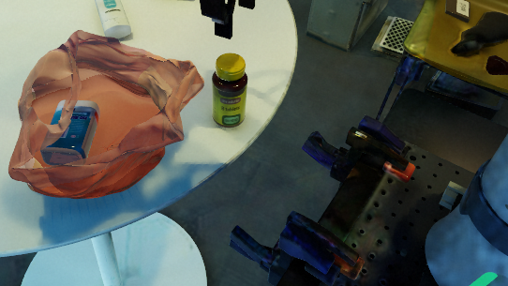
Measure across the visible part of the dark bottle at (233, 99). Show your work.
True span ≈ 4.8 cm
Opposite edges: (212, 99), (246, 100)
Apparent span = sqrt((246 - 212)^2 + (100 - 99)^2) = 34 px
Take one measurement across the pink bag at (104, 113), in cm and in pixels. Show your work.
True span ≈ 20.2 cm
Opposite edges: (79, 198), (125, 45)
Apparent span = sqrt((125 - 79)^2 + (198 - 45)^2) = 160 px
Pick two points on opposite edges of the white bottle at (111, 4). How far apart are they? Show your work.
True span ≈ 4.4 cm
Opposite edges: (97, 9), (120, 2)
Apparent span = sqrt((120 - 97)^2 + (9 - 2)^2) = 24 px
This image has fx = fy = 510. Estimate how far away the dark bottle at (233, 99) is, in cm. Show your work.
Depth = focal length * true span / apparent span = 510 * 4.8 / 34 = 72.0 cm
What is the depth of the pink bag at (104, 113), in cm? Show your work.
Depth = focal length * true span / apparent span = 510 * 20.2 / 160 = 64.4 cm
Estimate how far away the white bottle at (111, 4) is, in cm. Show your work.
Depth = focal length * true span / apparent span = 510 * 4.4 / 24 = 93.5 cm
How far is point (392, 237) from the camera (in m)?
0.68
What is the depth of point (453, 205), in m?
0.68
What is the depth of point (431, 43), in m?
1.43
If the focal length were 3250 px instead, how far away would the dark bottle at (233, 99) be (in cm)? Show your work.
Depth = focal length * true span / apparent span = 3250 * 4.8 / 34 = 458.8 cm
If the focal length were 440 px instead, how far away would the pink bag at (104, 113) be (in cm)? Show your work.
Depth = focal length * true span / apparent span = 440 * 20.2 / 160 = 55.5 cm
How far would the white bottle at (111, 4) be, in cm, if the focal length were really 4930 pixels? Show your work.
Depth = focal length * true span / apparent span = 4930 * 4.4 / 24 = 903.8 cm
